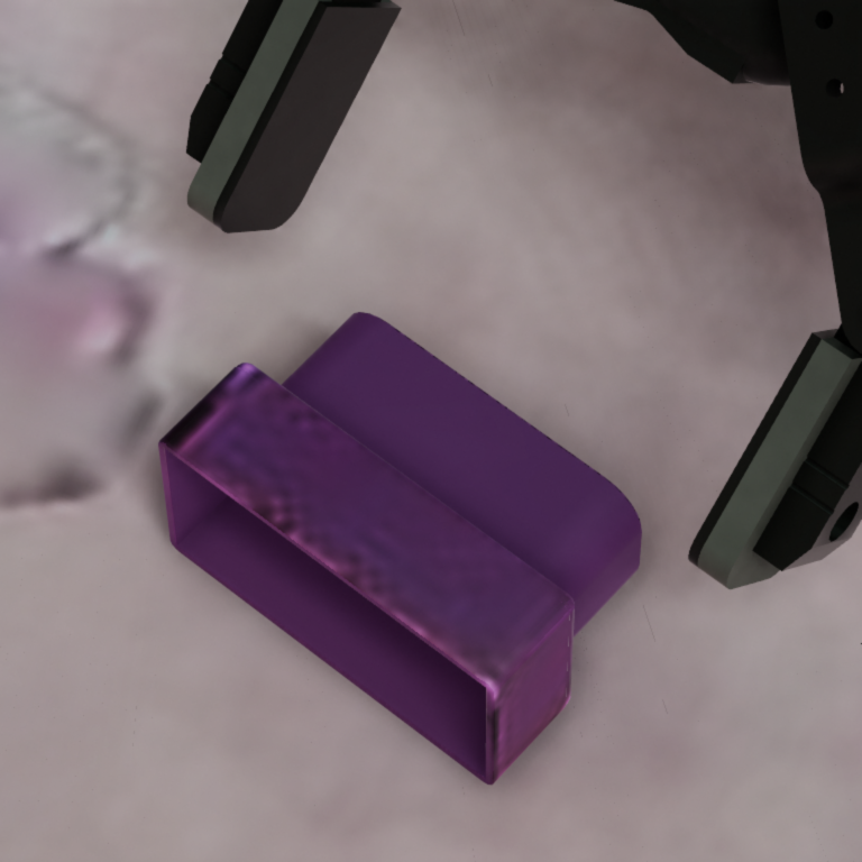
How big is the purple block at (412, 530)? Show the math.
Actual size: about 6.5 cm
Endpoints: (217, 382), (572, 651)
Apparent size = sqrt((572 - 217)^2 + (651 - 382)^2) = 445 px
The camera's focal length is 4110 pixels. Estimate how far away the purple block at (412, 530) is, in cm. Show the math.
Distance from the camera = focal length * actual size / apparent size = 4110 * 6.5 / 445 = 60.0 cm
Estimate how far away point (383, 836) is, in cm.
59.2
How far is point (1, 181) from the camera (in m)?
0.655
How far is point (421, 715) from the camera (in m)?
0.600
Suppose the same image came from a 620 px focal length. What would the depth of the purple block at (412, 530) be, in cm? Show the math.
Distance from the camera = focal length * actual size / apparent size = 620 * 6.5 / 445 = 9.1 cm
